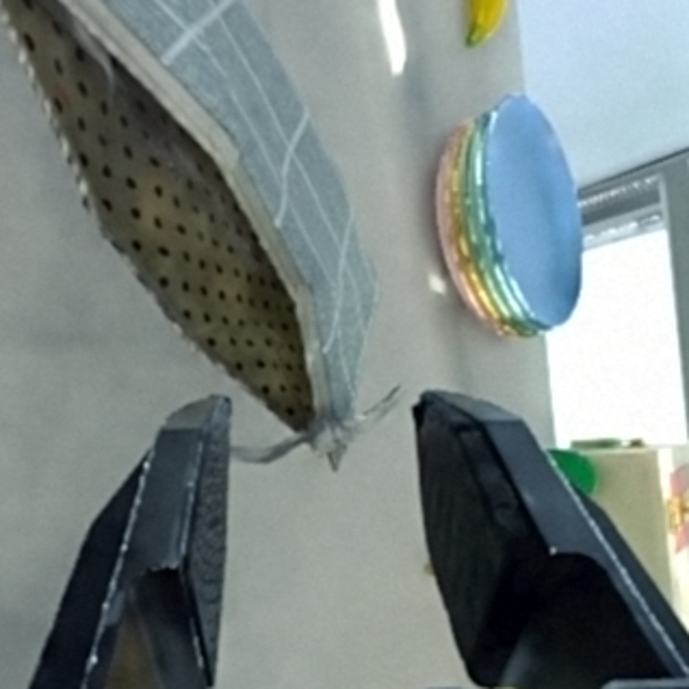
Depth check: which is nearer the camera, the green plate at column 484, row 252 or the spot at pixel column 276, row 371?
The spot at pixel column 276, row 371

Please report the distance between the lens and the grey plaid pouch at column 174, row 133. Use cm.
18.1 cm

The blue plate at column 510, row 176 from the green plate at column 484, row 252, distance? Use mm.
104 mm

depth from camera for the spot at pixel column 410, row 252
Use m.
0.441 m

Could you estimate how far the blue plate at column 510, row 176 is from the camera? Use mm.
495 mm

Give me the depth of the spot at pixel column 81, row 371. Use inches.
8.8 in

